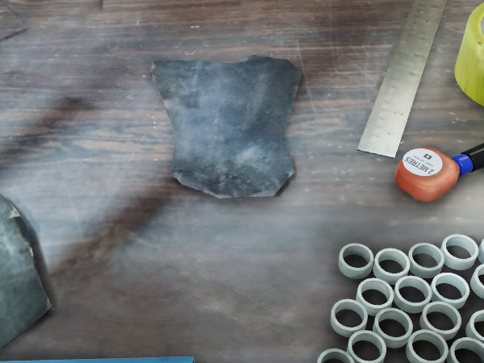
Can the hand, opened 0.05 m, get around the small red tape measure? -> Yep.
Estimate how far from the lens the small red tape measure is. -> About 0.391 m.
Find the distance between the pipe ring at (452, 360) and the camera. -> About 0.319 m.
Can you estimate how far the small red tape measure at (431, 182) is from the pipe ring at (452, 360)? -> About 0.125 m.
